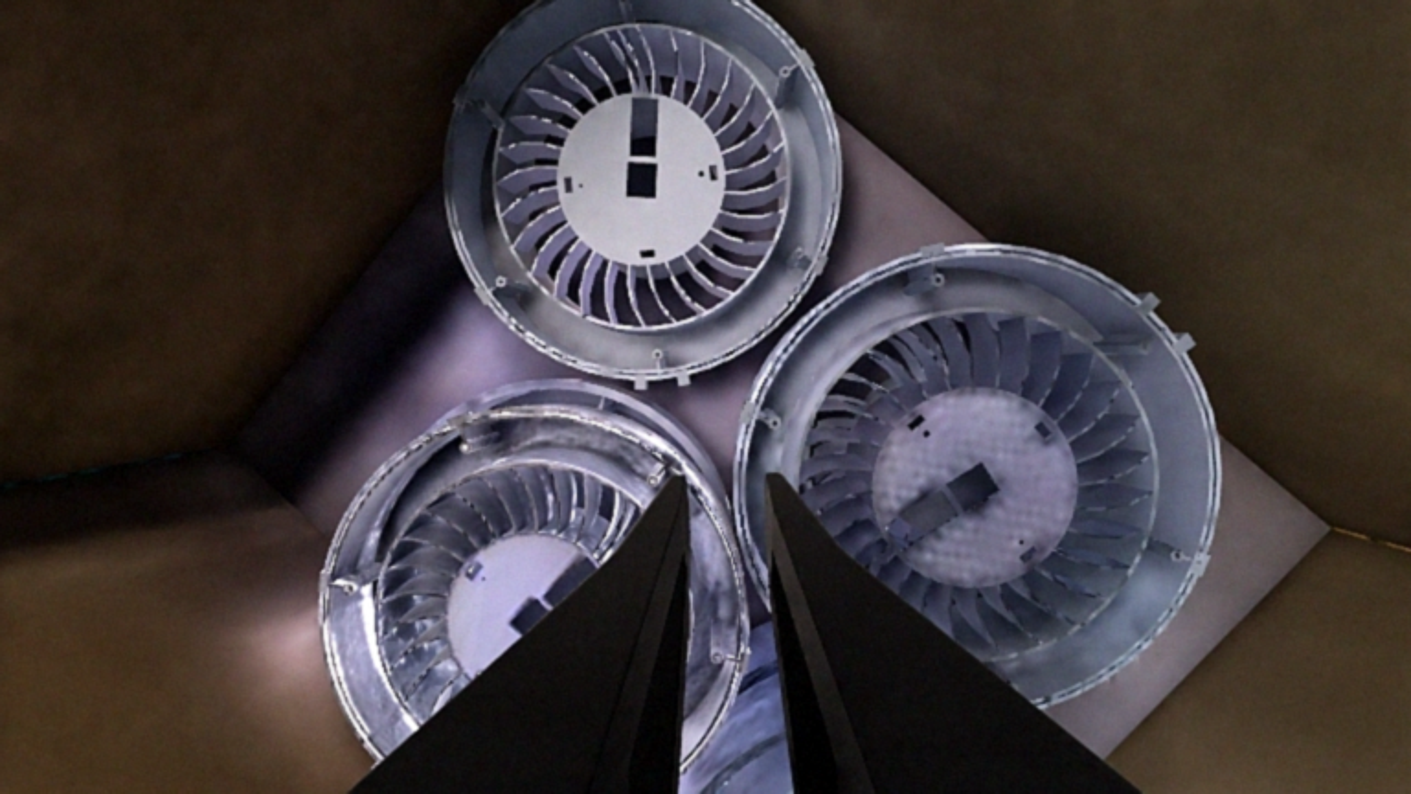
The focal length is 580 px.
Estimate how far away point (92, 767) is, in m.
0.16
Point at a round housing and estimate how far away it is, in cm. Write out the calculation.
Pixel: (1114, 412)
Endpoints: (755, 377), (1212, 539)
Span in pixels = √((1212 - 755)² + (539 - 377)²) = 485 px
Actual span ≈ 16.0 cm
Depth = focal length · actual span / span in pixels = 580 · 16.0 / 485 = 19.1 cm
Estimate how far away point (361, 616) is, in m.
0.24
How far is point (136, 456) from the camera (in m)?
0.24
